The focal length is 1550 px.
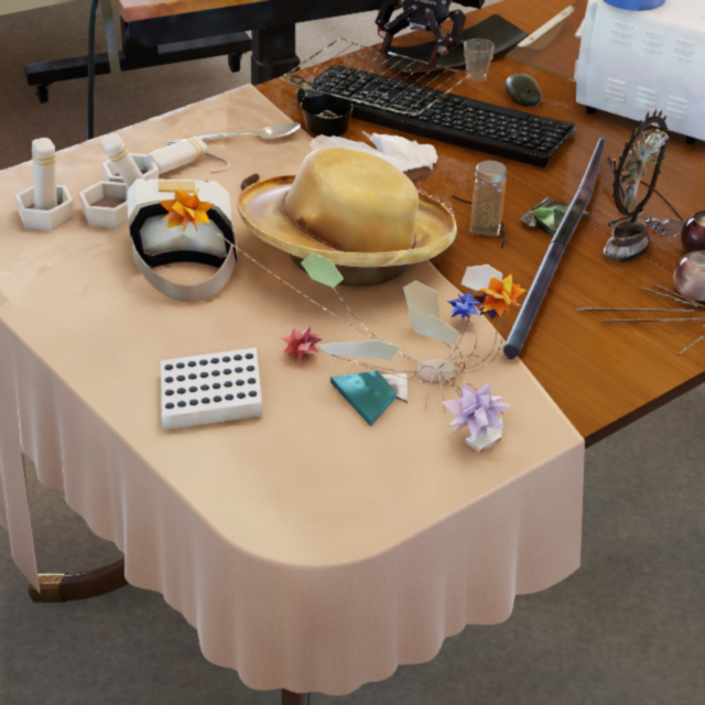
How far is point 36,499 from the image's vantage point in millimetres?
2916

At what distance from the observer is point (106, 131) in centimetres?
405.0

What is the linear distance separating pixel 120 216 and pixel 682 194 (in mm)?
848

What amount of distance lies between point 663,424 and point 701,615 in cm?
52.3

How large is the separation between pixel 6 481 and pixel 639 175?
1.015 metres

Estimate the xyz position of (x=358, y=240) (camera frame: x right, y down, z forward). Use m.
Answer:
(0.008, -0.152, 2.105)

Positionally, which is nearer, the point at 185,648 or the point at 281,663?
the point at 281,663

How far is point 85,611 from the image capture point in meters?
2.689

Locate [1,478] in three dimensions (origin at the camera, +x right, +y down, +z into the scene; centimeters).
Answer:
(-52.7, 18.9, 232.1)

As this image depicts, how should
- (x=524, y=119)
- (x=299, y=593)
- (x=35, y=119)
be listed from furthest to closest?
1. (x=35, y=119)
2. (x=524, y=119)
3. (x=299, y=593)

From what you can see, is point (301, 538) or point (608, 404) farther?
point (608, 404)

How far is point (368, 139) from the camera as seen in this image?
2.485m

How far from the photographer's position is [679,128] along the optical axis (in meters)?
2.461

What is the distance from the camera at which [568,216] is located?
7.336ft

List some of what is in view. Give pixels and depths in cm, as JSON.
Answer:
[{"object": "dark teal slab", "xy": [358, 391], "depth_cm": 194.6}, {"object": "straw hat", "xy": [304, 217], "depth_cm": 212.6}, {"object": "long dark rod", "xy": [524, 325], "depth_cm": 203.7}, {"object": "small white block", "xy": [208, 379], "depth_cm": 194.2}]

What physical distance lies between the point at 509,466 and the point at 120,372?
0.517 metres

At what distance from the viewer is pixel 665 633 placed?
2671mm

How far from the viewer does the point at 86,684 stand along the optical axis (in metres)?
2.559
